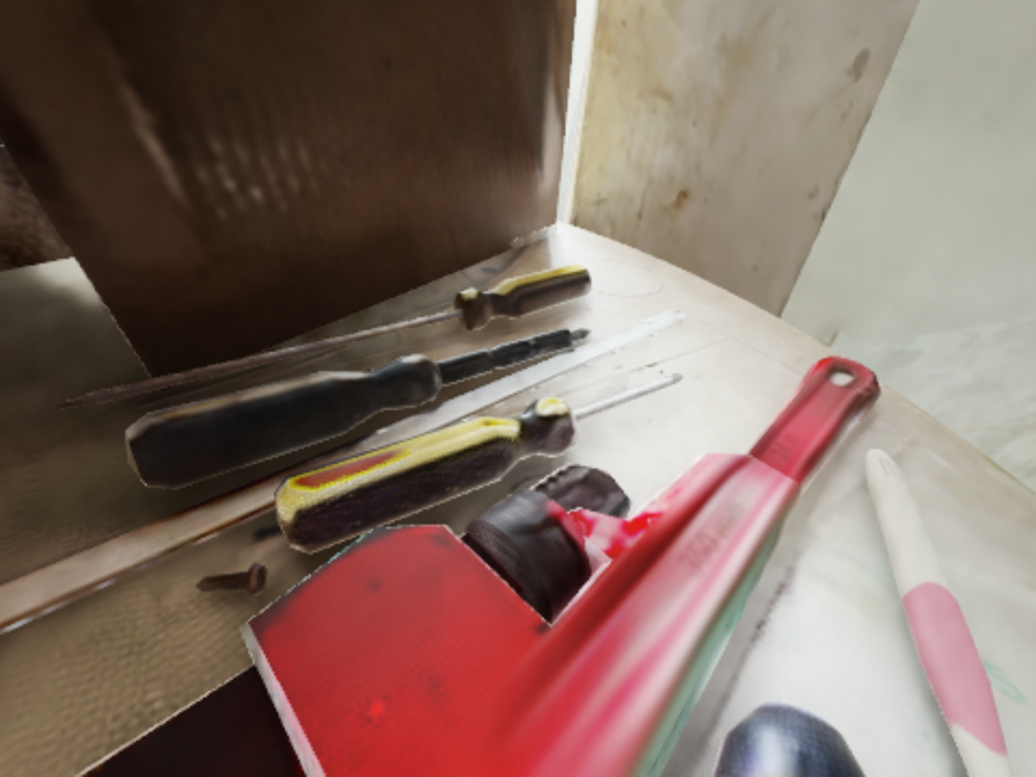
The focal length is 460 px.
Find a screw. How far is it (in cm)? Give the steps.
Pixel: (249, 579)
Endpoints: (200, 579), (267, 579)
Span in the image = 267 − 200 = 67 px
Actual span ≈ 1.5 cm
Distance = focal length × actual span ÷ span in the image = 460 × 1.5 ÷ 67 = 10.3 cm
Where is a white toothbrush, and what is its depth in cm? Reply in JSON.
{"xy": [948, 670], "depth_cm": 9.8}
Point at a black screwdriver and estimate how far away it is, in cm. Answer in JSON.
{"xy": [188, 432], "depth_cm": 11.9}
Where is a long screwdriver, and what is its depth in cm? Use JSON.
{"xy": [527, 288], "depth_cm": 23.0}
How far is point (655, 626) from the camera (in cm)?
8.7
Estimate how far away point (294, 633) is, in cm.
7.8
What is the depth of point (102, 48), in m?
0.119
